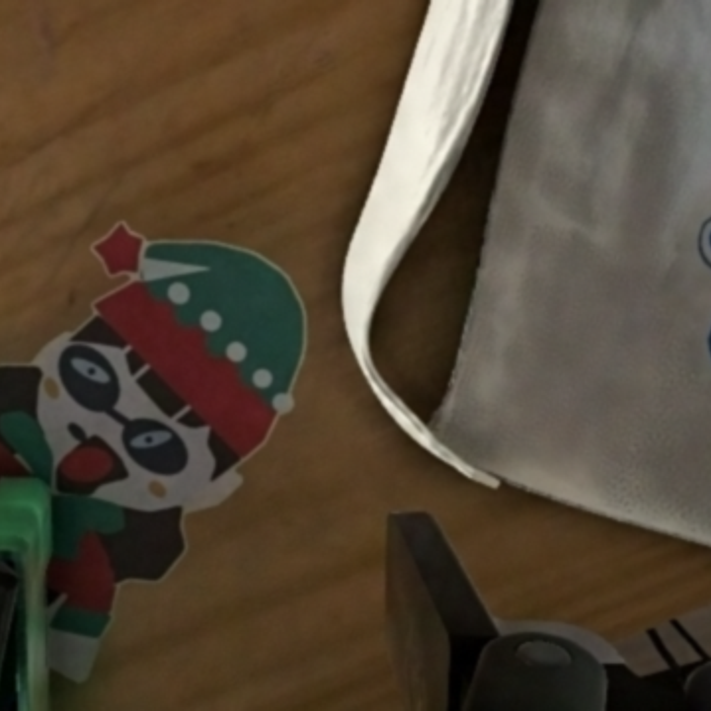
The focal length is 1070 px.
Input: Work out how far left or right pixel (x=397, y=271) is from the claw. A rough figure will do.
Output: 5 cm right.
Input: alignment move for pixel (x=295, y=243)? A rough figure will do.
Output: 3 cm right; 3 cm up.
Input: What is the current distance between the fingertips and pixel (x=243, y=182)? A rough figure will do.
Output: 13 cm.
